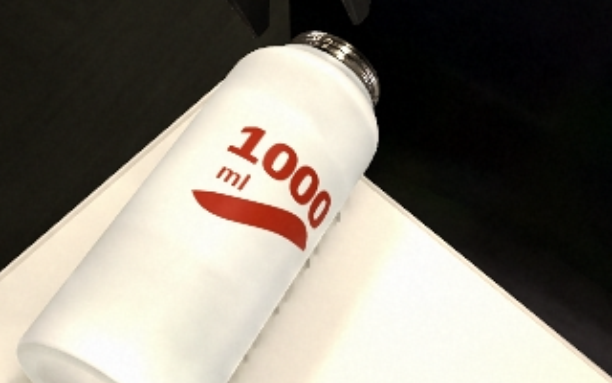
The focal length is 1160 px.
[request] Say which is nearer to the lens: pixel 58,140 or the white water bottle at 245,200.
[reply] The white water bottle at 245,200, it seems.
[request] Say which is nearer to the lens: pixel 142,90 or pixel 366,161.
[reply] Pixel 366,161, it seems.
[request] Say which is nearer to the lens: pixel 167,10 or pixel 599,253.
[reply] Pixel 599,253, it seems.
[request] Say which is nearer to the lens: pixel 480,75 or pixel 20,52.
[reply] Pixel 480,75, it seems.
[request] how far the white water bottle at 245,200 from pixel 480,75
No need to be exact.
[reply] roughly 0.3 meters
